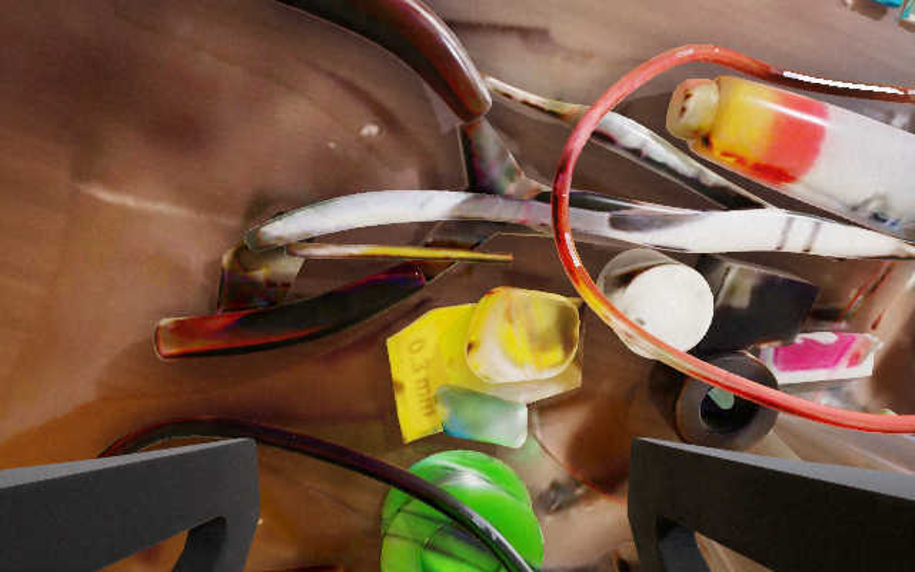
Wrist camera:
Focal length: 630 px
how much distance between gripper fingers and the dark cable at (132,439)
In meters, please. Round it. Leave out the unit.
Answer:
0.12
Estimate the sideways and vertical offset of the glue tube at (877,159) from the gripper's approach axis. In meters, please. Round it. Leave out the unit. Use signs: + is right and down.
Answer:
[0.11, -0.05]
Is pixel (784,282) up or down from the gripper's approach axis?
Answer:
up
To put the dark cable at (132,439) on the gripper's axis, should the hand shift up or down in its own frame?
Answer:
down
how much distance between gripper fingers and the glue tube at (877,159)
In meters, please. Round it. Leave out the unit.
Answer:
0.15
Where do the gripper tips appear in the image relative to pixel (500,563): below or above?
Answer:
above
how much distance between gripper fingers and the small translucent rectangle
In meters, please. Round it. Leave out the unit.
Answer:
0.09
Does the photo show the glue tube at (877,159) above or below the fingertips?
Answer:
above
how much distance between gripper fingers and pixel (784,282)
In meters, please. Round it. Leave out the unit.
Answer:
0.13
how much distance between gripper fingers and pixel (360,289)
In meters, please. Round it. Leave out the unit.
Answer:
0.08
